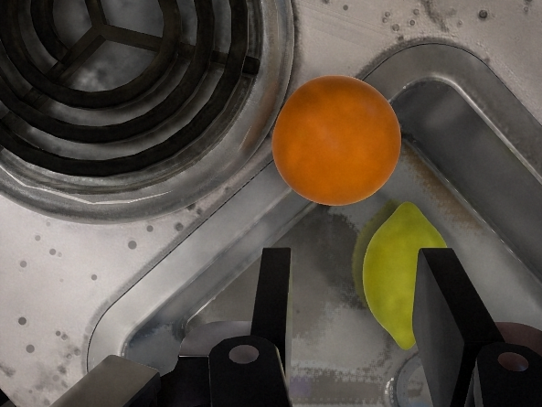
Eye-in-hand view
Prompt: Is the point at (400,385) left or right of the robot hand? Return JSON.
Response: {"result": "right"}

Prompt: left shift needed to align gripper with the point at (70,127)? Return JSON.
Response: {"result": true}

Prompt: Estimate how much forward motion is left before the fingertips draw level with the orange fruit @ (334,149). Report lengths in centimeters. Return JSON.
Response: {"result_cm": 5.6}

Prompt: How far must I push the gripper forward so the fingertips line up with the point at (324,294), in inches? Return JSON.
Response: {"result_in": 5.1}

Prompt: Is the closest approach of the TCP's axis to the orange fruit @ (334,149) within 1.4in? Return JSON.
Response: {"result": true}

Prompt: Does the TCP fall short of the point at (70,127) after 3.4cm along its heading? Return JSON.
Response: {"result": true}

